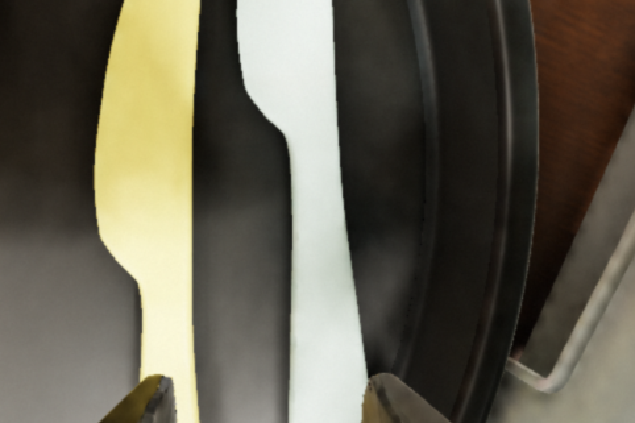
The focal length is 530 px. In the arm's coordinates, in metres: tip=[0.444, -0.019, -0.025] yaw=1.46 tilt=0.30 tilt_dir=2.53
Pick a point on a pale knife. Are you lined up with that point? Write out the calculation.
Pale knife: pixel (268, 44)
Spot straight below the gripper: (244, 324)
Offset right in the picture ~ 0.007 m
Offset up in the picture ~ 0.068 m
Picture right, in the arm's axes = (cos(yaw), sin(yaw)) = (cos(1.46), sin(1.46)) = (0.111, 0.994)
Picture up, in the arm's axes = (-sin(yaw), cos(yaw)) = (-0.994, 0.111)
Move = offset right * picture right + offset up * picture up = 0.007 * (0.111, 0.994) + 0.068 * (-0.994, 0.111) = (-0.067, 0.015) m
Target = tip + move = (0.444, -0.019) + (-0.067, 0.015) = (0.377, -0.004) m
Length of the move = sqrt((-0.067)**2 + 0.015**2) = 0.069 m
Lined up (within 0.02 m)? 0.069 >= 0.02, so no
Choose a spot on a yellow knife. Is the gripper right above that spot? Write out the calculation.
Yellow knife: pixel (135, 131)
Spot straight below the gripper: (244, 324)
Offset right in the picture ~ -0.025 m
Offset up in the picture ~ 0.049 m
Picture right, in the arm's axes = (cos(yaw), sin(yaw)) = (cos(1.46), sin(1.46)) = (0.111, 0.994)
Picture up, in the arm's axes = (-sin(yaw), cos(yaw)) = (-0.994, 0.111)
Move = offset right * picture right + offset up * picture up = -0.025 * (0.111, 0.994) + 0.049 * (-0.994, 0.111) = (-0.051, -0.019) m
Target = tip + move = (0.444, -0.019) + (-0.051, -0.019) = (0.393, -0.038) m
Length of the move = sqrt((-0.051)**2 + (-0.019)**2) = 0.054 m
Lined up (within 0.02 m)? 0.054 >= 0.02, so no
